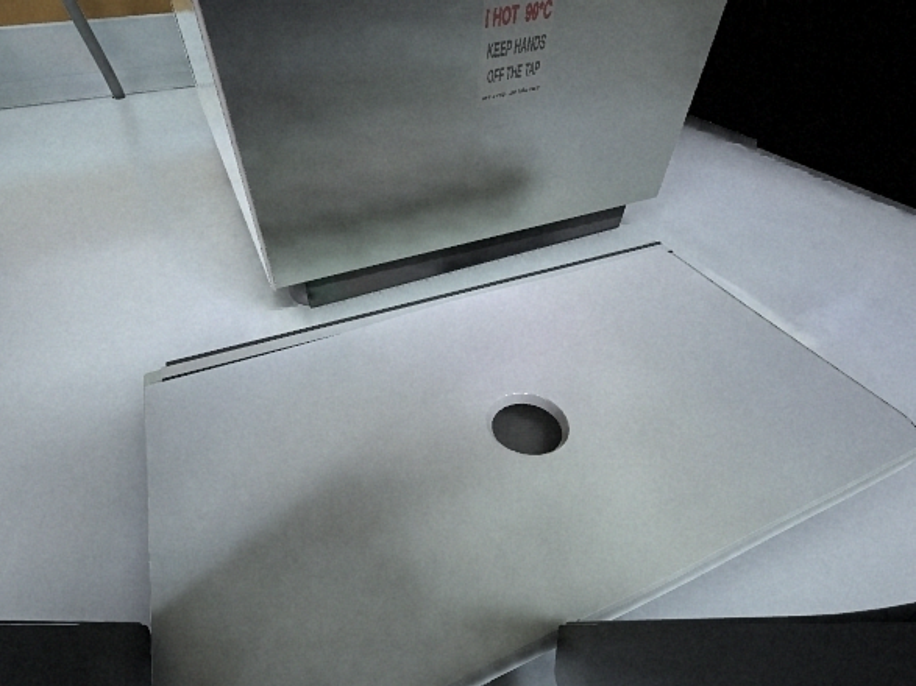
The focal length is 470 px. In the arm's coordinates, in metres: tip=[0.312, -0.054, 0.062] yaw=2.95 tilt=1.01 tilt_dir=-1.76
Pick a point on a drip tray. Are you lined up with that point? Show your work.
Drip tray: at (223, 356)
Where the gripper would land, going straight down: (358, 656)
Offset right in the image ≈ -0.044 m
Offset up in the image ≈ 0.073 m
Image right, in the arm's axes = (cos(yaw), sin(yaw)) = (cos(2.95), sin(2.95)) = (-0.982, 0.190)
Image up, in the arm's axes = (-sin(yaw), cos(yaw)) = (-0.190, -0.982)
Move = offset right × image right + offset up × image up = -0.044 × (-0.982, 0.190) + 0.073 × (-0.190, -0.982) = (0.029, -0.080) m
Target = tip + move = (0.312, -0.054) + (0.029, -0.080) = (0.341, -0.134) m
Length of the move = √(0.029² + (-0.080)²) = 0.085 m
Lined up (within 0.02 m)? 0.085 ≥ 0.02, so no
